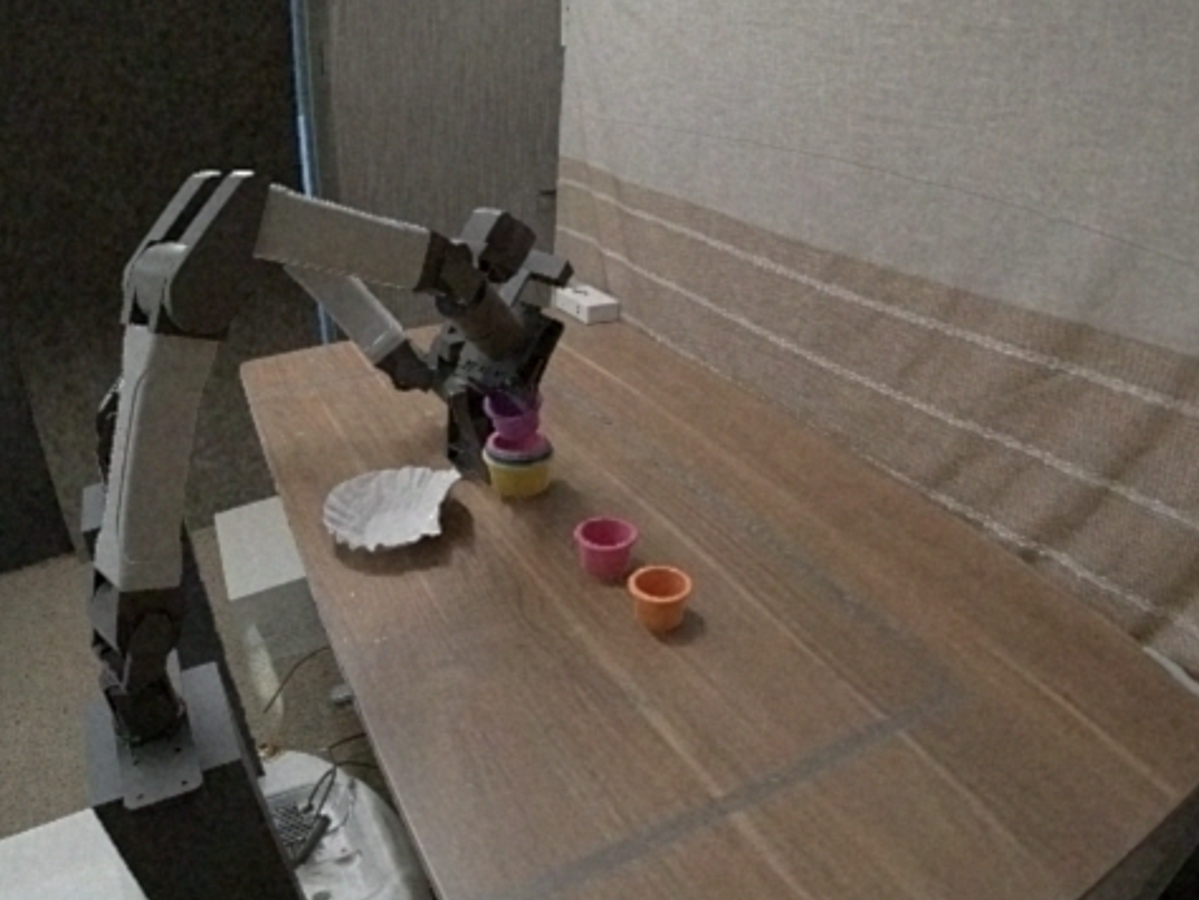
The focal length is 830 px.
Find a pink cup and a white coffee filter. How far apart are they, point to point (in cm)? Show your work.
Pink cup: pixel (598, 537), depth ≈ 87.7 cm
White coffee filter: pixel (370, 527), depth ≈ 92.8 cm
Gap across the image ≈ 26.2 cm
Depth gap = 92.8 - 87.7 = 5.1 cm
Total distance = sqrt(gap across the image^2 + depth gap^2) = sqrt(26.2^2 + 5.1^2) = 26.7 cm
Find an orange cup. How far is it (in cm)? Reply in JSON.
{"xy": [656, 605], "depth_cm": 75.9}
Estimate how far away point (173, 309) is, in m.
0.50
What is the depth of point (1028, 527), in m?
0.89
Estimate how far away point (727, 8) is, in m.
1.06
